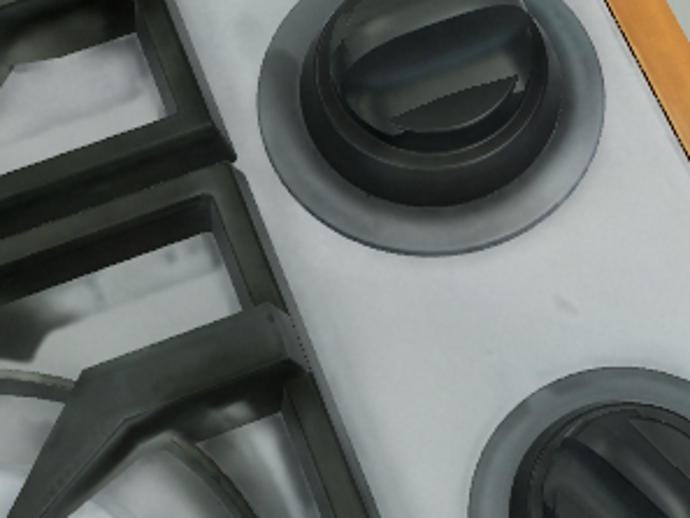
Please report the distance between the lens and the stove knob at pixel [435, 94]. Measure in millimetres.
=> 264 millimeters
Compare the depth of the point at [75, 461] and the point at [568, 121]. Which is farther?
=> the point at [568, 121]
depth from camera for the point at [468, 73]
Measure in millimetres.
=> 265 millimeters
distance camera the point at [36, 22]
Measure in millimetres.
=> 278 millimeters
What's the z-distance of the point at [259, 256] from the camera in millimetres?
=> 261 millimeters
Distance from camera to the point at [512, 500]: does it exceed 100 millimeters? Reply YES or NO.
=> YES
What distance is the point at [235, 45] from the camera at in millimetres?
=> 289 millimeters
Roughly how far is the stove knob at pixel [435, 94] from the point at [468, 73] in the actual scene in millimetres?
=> 6 millimeters
